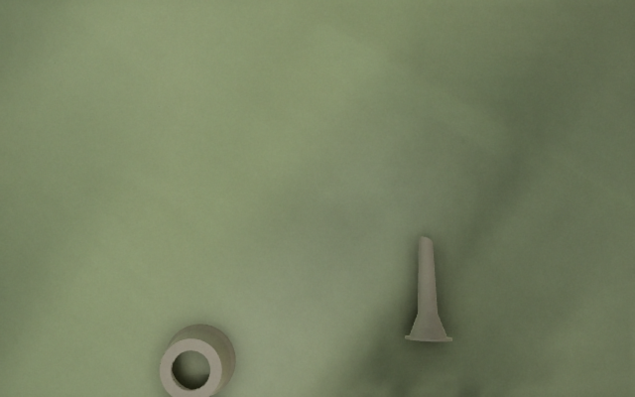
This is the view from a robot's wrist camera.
Point (x=349, y=342) lies at roughly 9 inches from the camera.
The camera sees point (x=374, y=232) at a depth of 9 inches.
Along the camera's viewing axis, the beige coupler ring at (x=220, y=375) is 8 inches out.
Between the beige coupler ring at (x=220, y=375) and point (x=11, y=81), the distance is 7 inches.
Along the camera's viewing axis, point (x=11, y=81) is 9 inches out.
